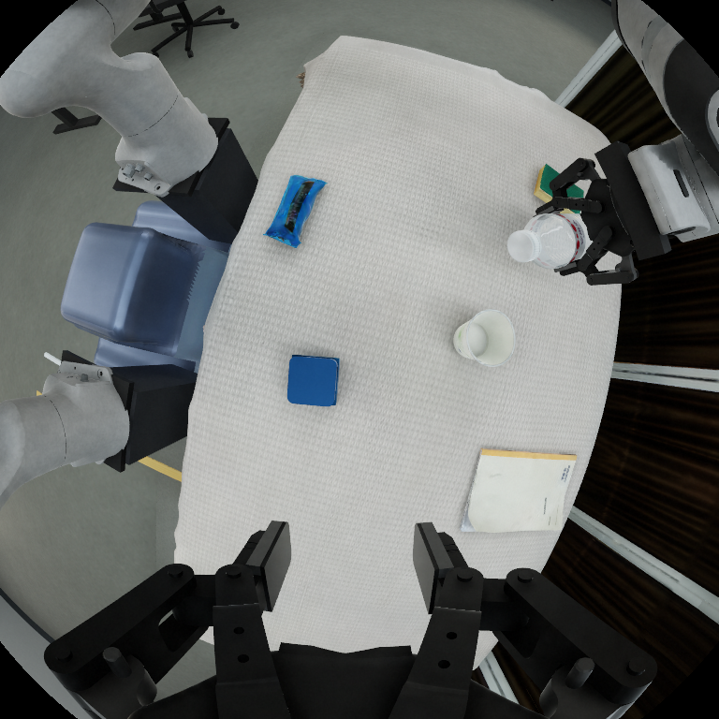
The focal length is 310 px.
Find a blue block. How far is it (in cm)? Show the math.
Position in the image: (319, 387)
Edge pixels: (311, 405), (315, 355)
Span in the image = √((315 - 311)² + (405 - 355)²) = 50 px
Physical span ≈ 6.1 cm
Depth = focal length × physical span / span in the image = 310 × 6.1 / 50 = 37.8 cm
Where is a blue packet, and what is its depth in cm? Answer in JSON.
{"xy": [292, 211], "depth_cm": 40.8}
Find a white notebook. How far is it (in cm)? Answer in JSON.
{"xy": [491, 503], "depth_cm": 44.0}
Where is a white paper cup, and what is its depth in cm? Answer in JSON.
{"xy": [482, 336], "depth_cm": 44.2}
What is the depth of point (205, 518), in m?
0.442
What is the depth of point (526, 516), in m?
0.446
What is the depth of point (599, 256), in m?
0.260
